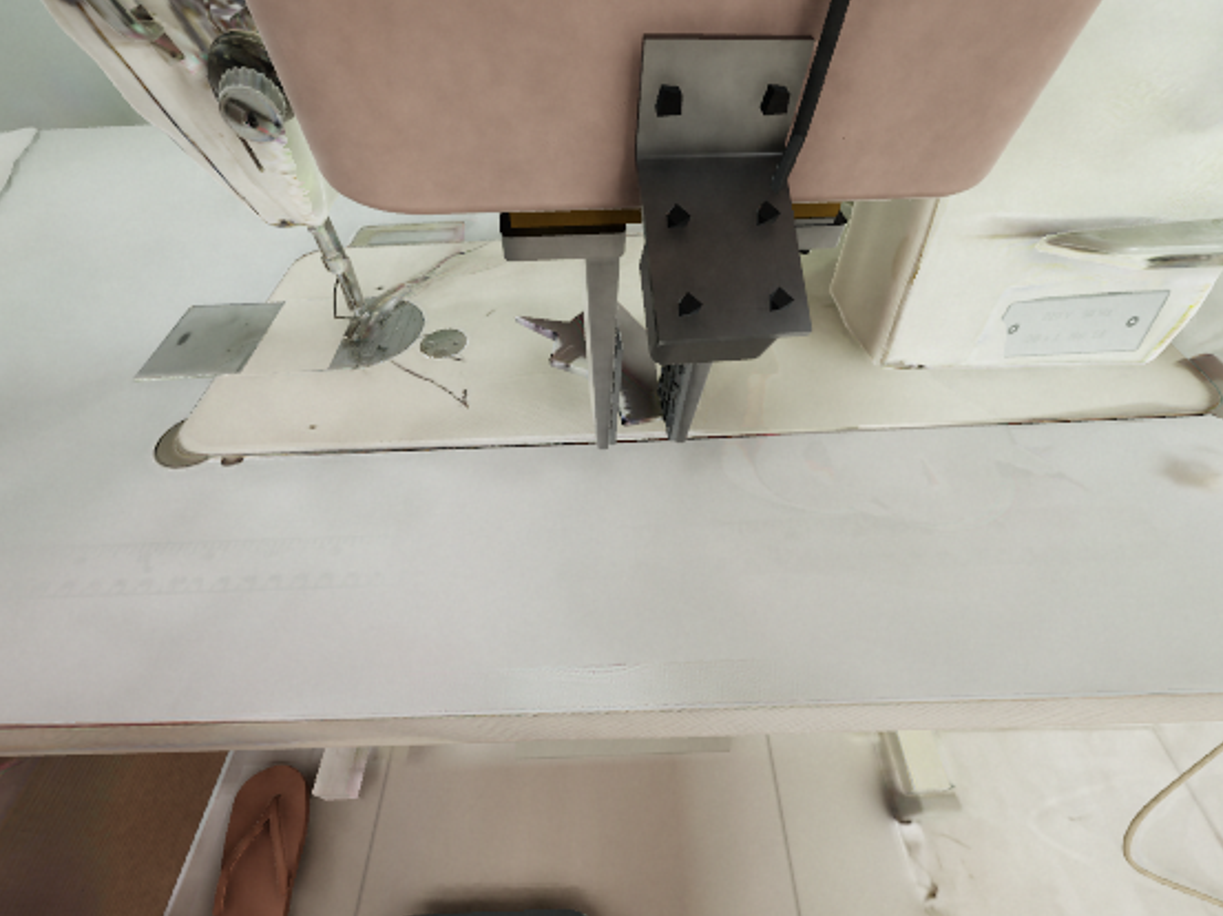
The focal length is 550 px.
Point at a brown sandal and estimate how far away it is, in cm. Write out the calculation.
Location: (253, 870)
Edges: (214, 895), (289, 908)
Apparent size = sqrt((289 - 214)^2 + (908 - 895)^2) = 76 px
Actual size: about 10.3 cm
Depth = focal length * actual size / apparent size = 550 * 10.3 / 76 = 74.5 cm
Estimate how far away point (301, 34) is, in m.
0.08
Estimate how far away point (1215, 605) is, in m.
0.19
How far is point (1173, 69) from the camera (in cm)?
17.2
